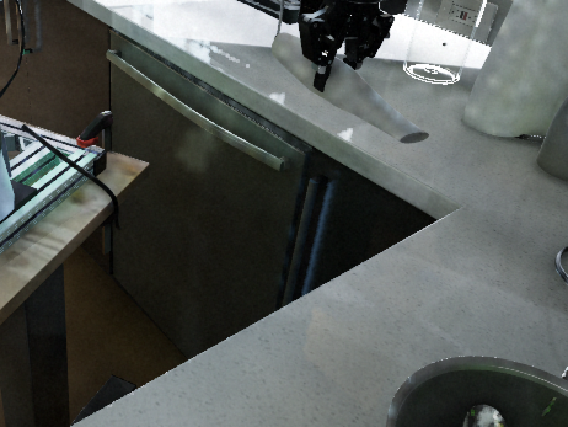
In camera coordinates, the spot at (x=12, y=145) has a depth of 104 centimeters.
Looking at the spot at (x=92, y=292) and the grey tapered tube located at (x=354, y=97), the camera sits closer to the grey tapered tube located at (x=354, y=97).
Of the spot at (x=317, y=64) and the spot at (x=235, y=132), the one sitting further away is the spot at (x=235, y=132).
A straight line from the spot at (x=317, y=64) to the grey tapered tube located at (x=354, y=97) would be 7 centimeters long.
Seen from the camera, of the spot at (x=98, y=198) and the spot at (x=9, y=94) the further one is the spot at (x=9, y=94).
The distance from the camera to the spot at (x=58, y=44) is 150 centimeters.
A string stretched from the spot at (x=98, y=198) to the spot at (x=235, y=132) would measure 27 centimeters.
